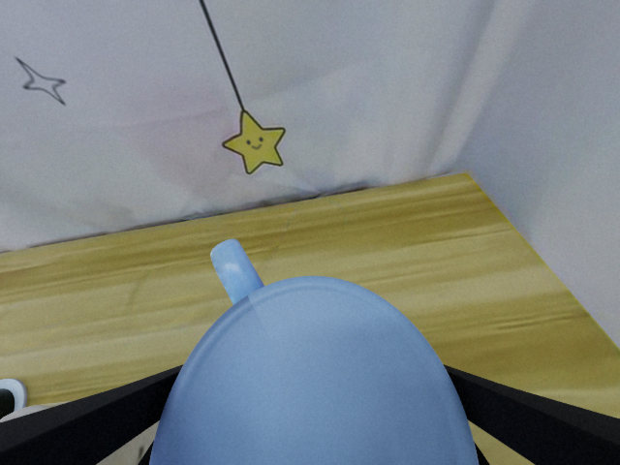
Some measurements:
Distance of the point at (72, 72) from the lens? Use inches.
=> Maybe 7.9 inches.
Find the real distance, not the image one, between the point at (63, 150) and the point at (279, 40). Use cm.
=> roughly 29.6 centimeters
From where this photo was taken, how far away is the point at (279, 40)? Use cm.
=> About 21.1 centimeters from the camera.
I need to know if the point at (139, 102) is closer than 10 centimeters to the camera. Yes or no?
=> no
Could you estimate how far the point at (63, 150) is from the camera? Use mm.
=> 255 millimeters.
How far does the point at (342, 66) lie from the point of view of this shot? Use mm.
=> That's 227 millimeters.
